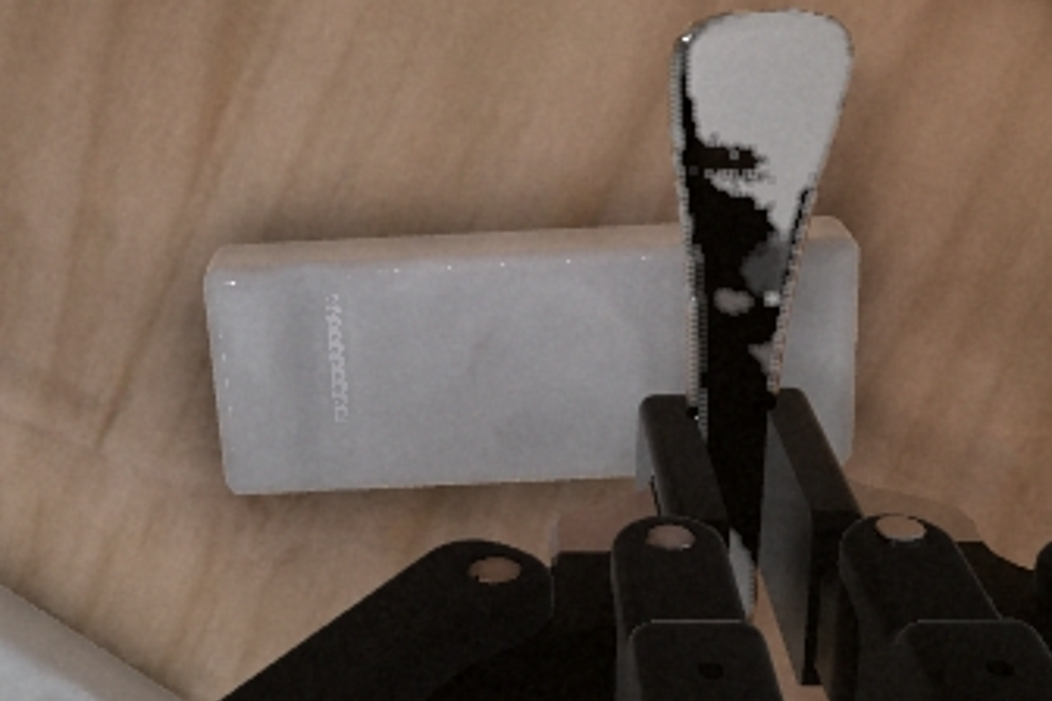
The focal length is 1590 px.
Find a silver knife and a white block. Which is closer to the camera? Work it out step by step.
Silver knife: at (749, 211), depth ≈ 18.7 cm
White block: at (339, 373), depth ≈ 24.1 cm
Comparison: 18.7 < 24.1
Answer: silver knife
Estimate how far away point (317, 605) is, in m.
0.27
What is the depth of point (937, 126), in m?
0.25
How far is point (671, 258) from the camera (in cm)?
23.5
